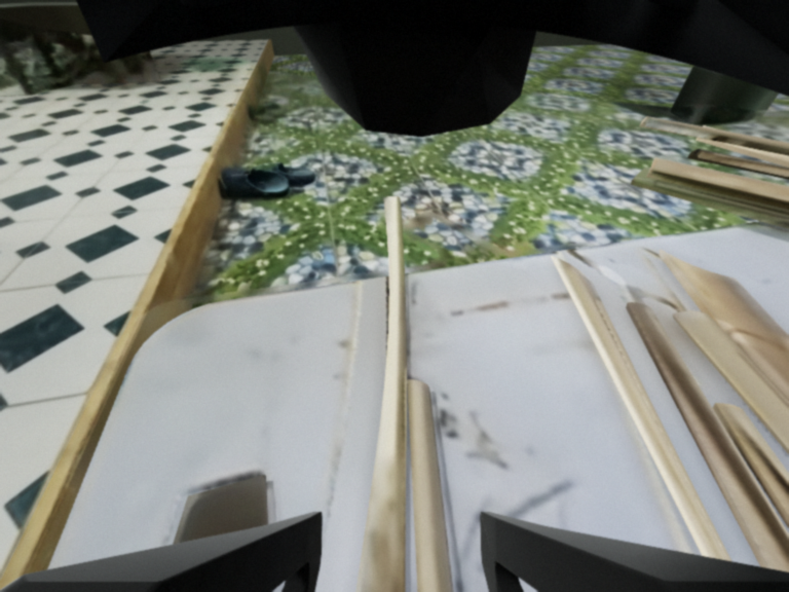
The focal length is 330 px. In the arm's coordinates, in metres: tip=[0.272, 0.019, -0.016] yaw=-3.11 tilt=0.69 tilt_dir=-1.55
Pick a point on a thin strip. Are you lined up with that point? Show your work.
Thin strip: pixel (423, 495)
Spot straight below the gripper: (400, 550)
Gap right in the picture ≈ 0.010 m
Gap up in the picture ≈ 0.016 m
Picture right, in the arm's axes = (cos(yaw), sin(yaw)) = (cos(-3.11), sin(-3.11)) = (-1.000, -0.032)
Picture up, in the arm's axes = (-sin(yaw), cos(yaw)) = (0.032, -1.000)
Move = gap right × picture right + gap up × picture up = 0.010 × (-1.000, -0.032) + 0.016 × (0.032, -1.000) = (-0.009, -0.016) m
New position = tip + move = (0.272, 0.019) + (-0.009, -0.016) = (0.263, 0.003) m
Length of the move = √((-0.009)² + (-0.016)²) = 0.018 m
Lined up (within 0.02 m)? 0.018 < 0.02, so yes
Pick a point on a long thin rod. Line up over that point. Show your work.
Long thin rod: pixel (373, 569)
Spot straight below the gripper: (400, 550)
Gap right in the picture ≈ -0.009 m
Gap up in the picture ≈ -0.006 m
Picture right, in the arm's axes = (cos(yaw), sin(yaw)) = (cos(-3.11), sin(-3.11)) = (-1.000, -0.032)
Picture up, in the arm's axes = (-sin(yaw), cos(yaw)) = (0.032, -1.000)
Move = gap right × picture right + gap up × picture up = -0.009 × (-1.000, -0.032) + (-0.006) × (0.032, -1.000) = (0.009, 0.006) m
New position = tip + move = (0.272, 0.019) + (0.009, 0.006) = (0.281, 0.025) m
Length of the move = √(0.009² + 0.006²) = 0.011 m
Lined up before moving (within 0.02 m)? 0.011 < 0.02, so yes
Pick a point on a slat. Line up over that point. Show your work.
Slat: pixel (777, 408)
Spot straight below the gripper: (400, 550)
Gap right in the picture ≈ 0.167 m
Gap up in the picture ≈ 0.049 m
Picture right, in the arm's axes = (cos(yaw), sin(yaw)) = (cos(-3.11), sin(-3.11)) = (-1.000, -0.032)
Picture up, in the arm's axes = (-sin(yaw), cos(yaw)) = (0.032, -1.000)
Move = gap right × picture right + gap up × picture up = 0.167 × (-1.000, -0.032) + 0.049 × (0.032, -1.000) = (-0.165, -0.054) m
New position = tip + move = (0.272, 0.019) + (-0.165, -0.054) = (0.107, -0.035) m
Length of the move = √((-0.165)² + (-0.054)²) = 0.174 m
Lined up before moving (within 0.02 m)? 0.174 ≥ 0.02, so no
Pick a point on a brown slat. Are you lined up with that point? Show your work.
Brown slat: pixel (677, 177)
Spot straight below the gripper: (400, 550)
Gap right in the picture ≈ 0.248 m
Gap up in the picture ≈ 0.261 m
Picture right, in the arm's axes = (cos(yaw), sin(yaw)) = (cos(-3.11), sin(-3.11)) = (-1.000, -0.032)
Picture up, in the arm's axes = (-sin(yaw), cos(yaw)) = (0.032, -1.000)
Move = gap right × picture right + gap up × picture up = 0.248 × (-1.000, -0.032) + 0.261 × (0.032, -1.000) = (-0.240, -0.269) m
New position = tip + move = (0.272, 0.019) + (-0.240, -0.269) = (0.032, -0.250) m
Length of the move = √((-0.240)² + (-0.269)²) = 0.361 m
Lined up (within 0.02 m)? 0.361 ≥ 0.02, so no
